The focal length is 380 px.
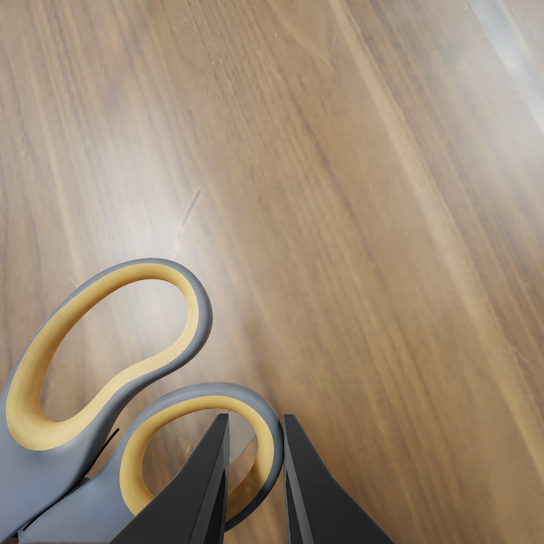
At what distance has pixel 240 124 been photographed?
0.202 metres

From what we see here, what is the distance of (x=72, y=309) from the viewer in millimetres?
114

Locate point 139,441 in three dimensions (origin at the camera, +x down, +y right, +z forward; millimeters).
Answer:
(49, -38, 106)

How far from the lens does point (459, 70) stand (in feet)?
0.690

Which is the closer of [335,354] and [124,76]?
[335,354]

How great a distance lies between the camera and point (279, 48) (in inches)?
8.38

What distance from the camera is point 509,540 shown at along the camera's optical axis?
16.0 centimetres

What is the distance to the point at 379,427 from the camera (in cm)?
16.9

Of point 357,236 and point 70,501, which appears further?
point 357,236

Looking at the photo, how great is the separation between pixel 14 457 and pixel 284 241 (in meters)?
0.134

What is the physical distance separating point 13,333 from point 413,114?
23.1cm

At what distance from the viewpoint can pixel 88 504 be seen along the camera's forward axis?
0.334 feet

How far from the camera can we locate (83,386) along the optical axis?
171mm

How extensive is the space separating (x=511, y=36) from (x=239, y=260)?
19.7 centimetres

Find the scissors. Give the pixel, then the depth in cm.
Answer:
[10, 485], 10.1 cm

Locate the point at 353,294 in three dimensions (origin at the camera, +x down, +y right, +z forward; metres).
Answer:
(0.011, 0.039, 0.182)

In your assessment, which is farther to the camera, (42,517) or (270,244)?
(270,244)

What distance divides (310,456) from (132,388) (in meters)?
0.054
